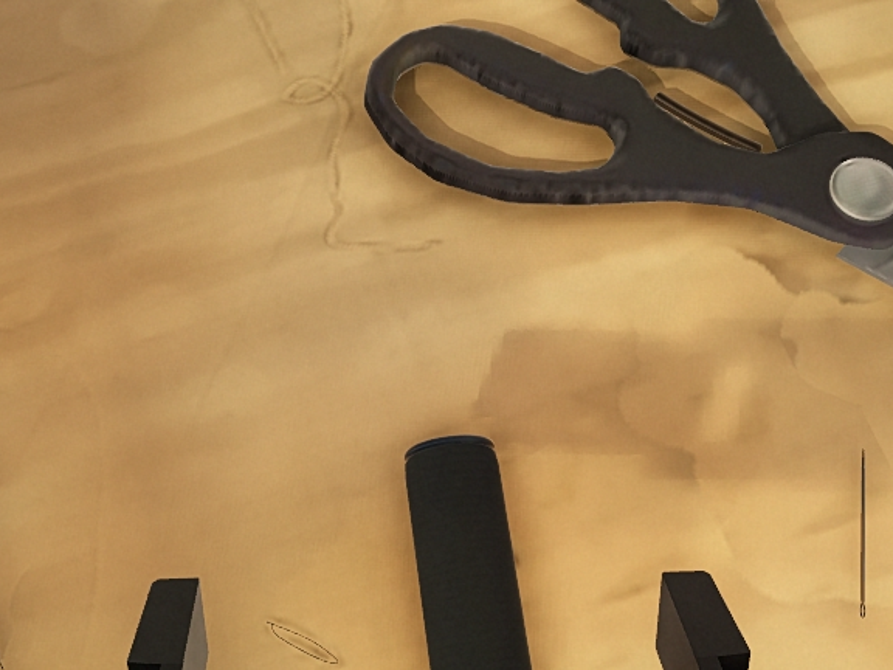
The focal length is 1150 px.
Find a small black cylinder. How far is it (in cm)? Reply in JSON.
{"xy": [461, 470], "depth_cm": 23.5}
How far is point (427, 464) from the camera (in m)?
0.238
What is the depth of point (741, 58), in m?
0.280
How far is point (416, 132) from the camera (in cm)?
28.0
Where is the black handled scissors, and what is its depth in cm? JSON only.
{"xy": [810, 141], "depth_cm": 27.1}
